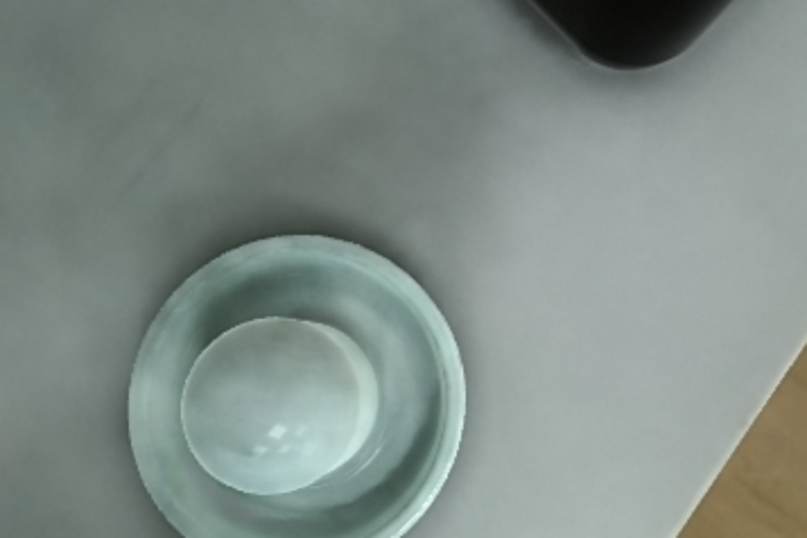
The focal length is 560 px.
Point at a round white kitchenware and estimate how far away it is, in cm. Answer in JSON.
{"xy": [233, 439], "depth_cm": 12.1}
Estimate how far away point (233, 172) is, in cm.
19.6
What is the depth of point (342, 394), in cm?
13.2
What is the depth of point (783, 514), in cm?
34.0
